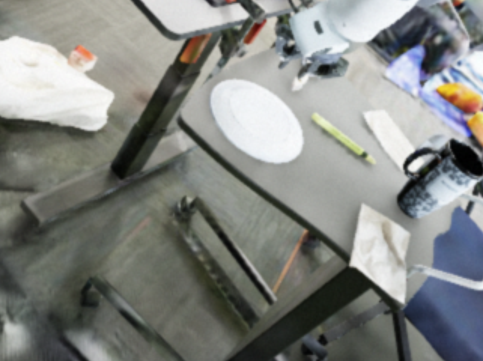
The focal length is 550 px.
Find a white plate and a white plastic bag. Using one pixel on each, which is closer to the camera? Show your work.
White plate: at (255, 119), depth ≈ 95.8 cm
White plastic bag: at (14, 68), depth ≈ 159.5 cm
Compare the depths: 95.8 < 159.5
Answer: white plate
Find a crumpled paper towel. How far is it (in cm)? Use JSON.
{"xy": [388, 269], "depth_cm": 89.8}
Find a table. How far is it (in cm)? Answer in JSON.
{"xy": [306, 303], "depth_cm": 106.5}
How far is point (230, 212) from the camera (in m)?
1.76
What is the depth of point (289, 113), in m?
1.04
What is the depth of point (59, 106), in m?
1.59
